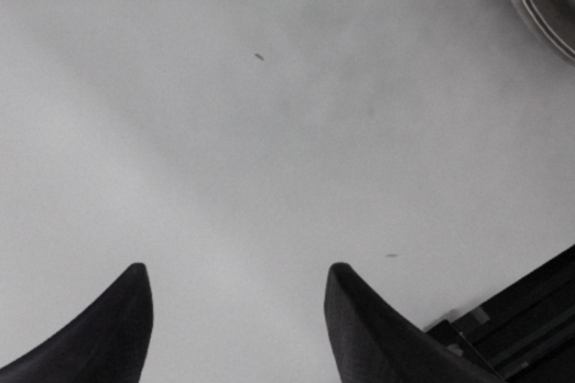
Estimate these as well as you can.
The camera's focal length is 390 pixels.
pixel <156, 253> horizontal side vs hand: left
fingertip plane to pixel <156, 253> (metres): 0.069
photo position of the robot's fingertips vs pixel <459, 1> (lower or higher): lower
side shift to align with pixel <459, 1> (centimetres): 9.6 right
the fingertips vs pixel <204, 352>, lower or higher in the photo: higher
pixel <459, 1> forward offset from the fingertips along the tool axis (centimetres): 9.0
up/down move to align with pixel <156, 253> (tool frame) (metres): 0.033 down
